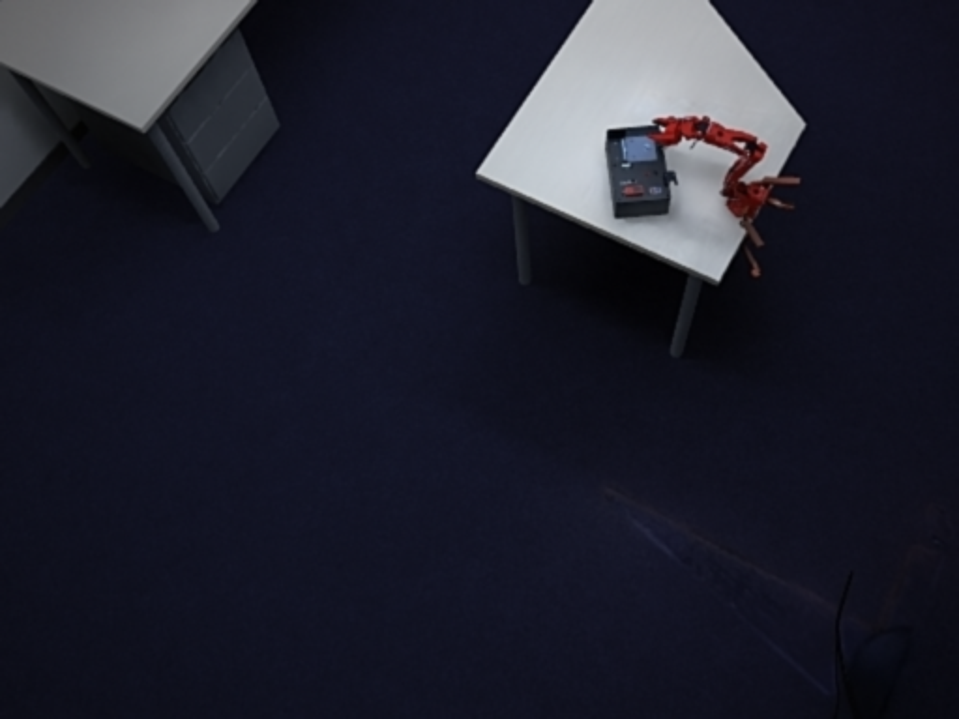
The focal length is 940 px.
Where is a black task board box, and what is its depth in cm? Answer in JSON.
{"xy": [643, 182], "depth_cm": 264.9}
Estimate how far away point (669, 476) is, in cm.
312.4
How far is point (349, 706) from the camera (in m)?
2.904
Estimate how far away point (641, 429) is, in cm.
319.9
